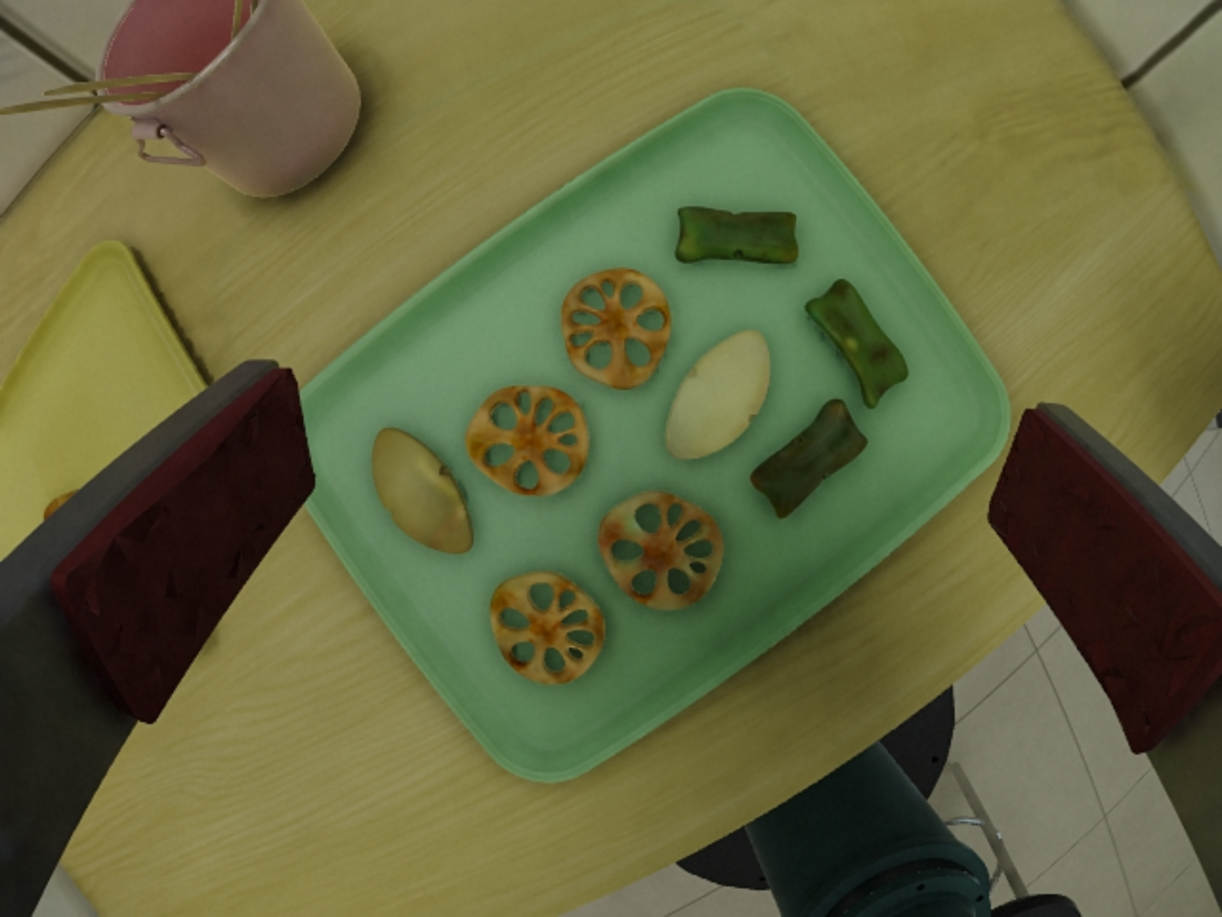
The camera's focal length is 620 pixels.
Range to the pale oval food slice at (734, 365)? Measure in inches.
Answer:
I'd estimate 10.3 in.
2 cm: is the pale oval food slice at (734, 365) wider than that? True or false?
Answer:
true
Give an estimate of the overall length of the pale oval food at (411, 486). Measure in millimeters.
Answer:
That's around 66 mm.
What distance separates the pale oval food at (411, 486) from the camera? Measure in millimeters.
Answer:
The pale oval food at (411, 486) sits about 262 mm away.
